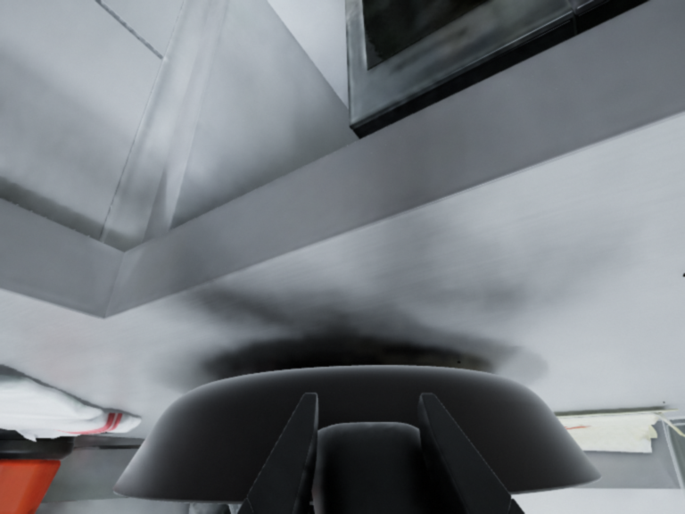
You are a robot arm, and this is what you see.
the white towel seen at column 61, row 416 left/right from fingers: left by 29.7 cm
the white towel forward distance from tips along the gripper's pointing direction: 13.5 cm
